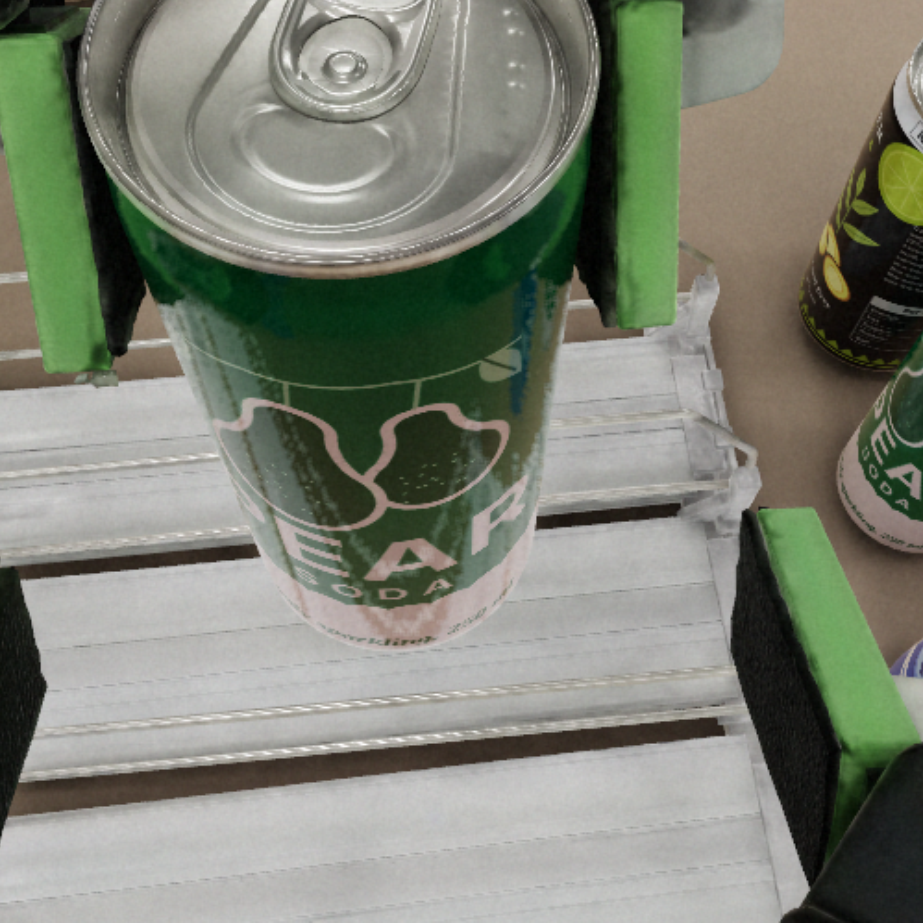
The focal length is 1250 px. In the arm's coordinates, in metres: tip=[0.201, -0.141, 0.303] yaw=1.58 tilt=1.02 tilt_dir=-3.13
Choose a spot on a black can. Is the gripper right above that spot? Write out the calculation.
Black can: at (922, 219)
Going straight down, the gripper lands at: (425, 829)
Offset right in the picture ≈ 0.164 m
Offset up in the picture ≈ 0.160 m
Picture right, in the arm's axes = (cos(yaw), sin(yaw)) = (cos(1.58), sin(1.58)) = (-0.009, 1.000)
Picture up, in the arm's axes = (-sin(yaw), cos(yaw)) = (-1.000, -0.009)
Move = offset right × picture right + offset up × picture up = 0.164 × (-0.009, 1.000) + 0.160 × (-1.000, -0.009) = (-0.161, 0.163) m
Target = tip + move = (0.201, -0.141) + (-0.161, 0.163) = (0.040, 0.022) m
Distance to move = √((-0.161)² + 0.163²) = 0.229 m
Lined up (within 0.02 m)? 0.229 ≥ 0.02, so no
